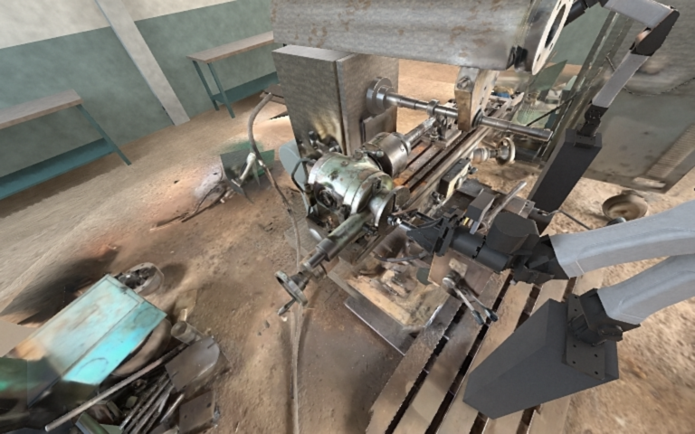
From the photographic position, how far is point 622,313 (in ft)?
1.581

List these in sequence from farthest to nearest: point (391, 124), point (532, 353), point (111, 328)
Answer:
point (111, 328) → point (391, 124) → point (532, 353)

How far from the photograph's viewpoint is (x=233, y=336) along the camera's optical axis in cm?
167.6

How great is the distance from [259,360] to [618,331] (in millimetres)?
1660

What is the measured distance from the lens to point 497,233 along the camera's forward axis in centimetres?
43.2

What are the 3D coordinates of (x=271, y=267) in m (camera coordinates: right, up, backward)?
(-0.615, -0.409, -2.029)

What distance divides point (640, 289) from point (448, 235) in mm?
344

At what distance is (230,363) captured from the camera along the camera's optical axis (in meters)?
1.565

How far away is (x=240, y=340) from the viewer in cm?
165.4

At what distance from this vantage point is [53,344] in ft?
4.387

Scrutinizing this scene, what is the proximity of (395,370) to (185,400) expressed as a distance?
1.236m

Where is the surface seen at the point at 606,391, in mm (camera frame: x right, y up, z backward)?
(1324, -889, -1272)

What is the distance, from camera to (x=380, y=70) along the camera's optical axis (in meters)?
1.061

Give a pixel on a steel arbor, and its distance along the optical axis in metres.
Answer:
(435, 108), 0.935 metres

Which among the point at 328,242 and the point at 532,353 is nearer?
the point at 328,242

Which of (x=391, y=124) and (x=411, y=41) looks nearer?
(x=411, y=41)

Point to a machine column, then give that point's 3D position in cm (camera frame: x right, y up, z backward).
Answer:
[309, 100], at (-17.0, 52.5, -112.6)

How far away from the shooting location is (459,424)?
1.205 meters

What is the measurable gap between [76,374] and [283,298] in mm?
1088
